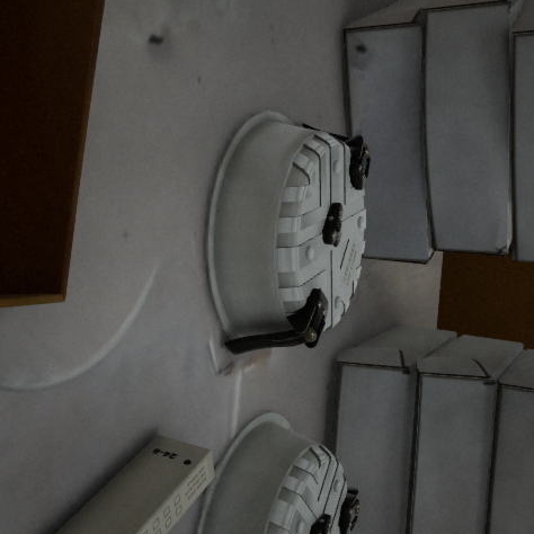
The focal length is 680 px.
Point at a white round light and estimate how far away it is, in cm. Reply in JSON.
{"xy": [303, 174], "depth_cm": 40.2}
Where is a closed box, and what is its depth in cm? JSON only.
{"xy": [460, 113], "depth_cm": 53.6}
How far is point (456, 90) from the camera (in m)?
0.530
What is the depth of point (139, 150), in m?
0.344
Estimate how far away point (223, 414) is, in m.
0.440
